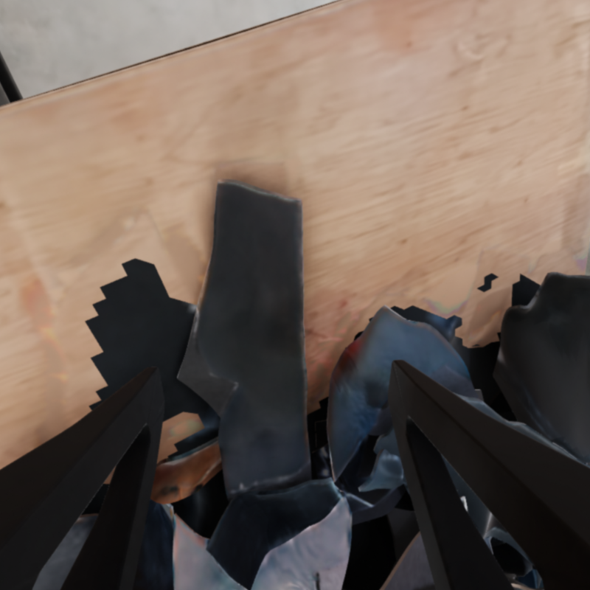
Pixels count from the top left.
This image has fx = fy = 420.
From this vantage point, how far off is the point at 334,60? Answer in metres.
0.113 m.
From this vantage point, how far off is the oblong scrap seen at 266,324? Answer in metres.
0.135 m.
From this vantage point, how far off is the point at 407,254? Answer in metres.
0.159 m.
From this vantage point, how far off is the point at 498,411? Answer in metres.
0.194 m.
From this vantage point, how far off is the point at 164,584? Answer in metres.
0.147 m.
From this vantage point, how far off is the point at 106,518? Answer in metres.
0.093 m.
